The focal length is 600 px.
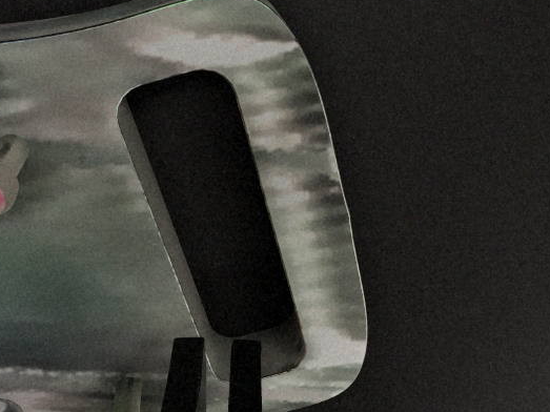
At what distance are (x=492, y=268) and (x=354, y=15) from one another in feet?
0.323

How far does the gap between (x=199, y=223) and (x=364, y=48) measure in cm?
6.9

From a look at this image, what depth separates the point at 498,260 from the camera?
0.201 meters

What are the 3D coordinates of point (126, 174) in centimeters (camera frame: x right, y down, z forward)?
(-3.6, -0.8, 14.5)

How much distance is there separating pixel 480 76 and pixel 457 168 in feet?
0.093

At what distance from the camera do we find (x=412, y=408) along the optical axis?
0.229 m

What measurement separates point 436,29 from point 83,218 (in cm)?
10.4

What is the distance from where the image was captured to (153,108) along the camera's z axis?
15.9cm

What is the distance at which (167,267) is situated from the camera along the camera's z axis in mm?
159

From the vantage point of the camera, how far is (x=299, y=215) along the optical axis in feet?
0.516

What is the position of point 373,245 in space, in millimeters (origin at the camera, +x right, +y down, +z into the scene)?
(31, 12, 191)

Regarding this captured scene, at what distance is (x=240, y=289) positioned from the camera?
0.630ft

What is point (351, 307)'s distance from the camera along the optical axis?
17.5cm

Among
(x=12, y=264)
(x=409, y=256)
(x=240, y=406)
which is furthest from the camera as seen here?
(x=409, y=256)

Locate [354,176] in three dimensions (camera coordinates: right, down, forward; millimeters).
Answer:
(23, -9, 178)

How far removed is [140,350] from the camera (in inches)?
6.75

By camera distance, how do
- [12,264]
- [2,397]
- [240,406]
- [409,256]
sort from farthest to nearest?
[409,256], [2,397], [12,264], [240,406]

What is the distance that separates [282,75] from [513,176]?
0.288 feet

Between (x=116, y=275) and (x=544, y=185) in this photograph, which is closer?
(x=116, y=275)

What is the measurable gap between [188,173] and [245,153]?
0.056 feet

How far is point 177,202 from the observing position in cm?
17.4

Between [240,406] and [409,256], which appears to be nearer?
[240,406]

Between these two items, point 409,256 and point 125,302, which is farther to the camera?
point 409,256
